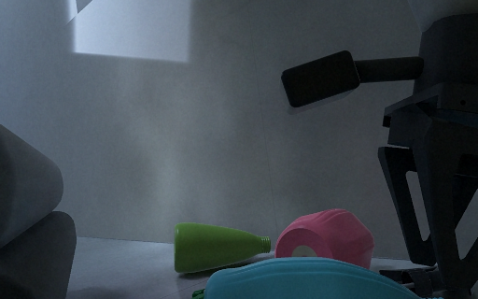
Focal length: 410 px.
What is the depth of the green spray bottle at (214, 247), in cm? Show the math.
True span: about 14.5 cm
Endpoints: (173, 247), (270, 247)
Apparent span = 270 - 173 = 97 px
Distance = focal length * true span / apparent span = 410 * 14.5 / 97 = 61.3 cm
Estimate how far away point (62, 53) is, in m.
1.232
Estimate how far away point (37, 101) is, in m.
1.410
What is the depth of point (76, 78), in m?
1.168
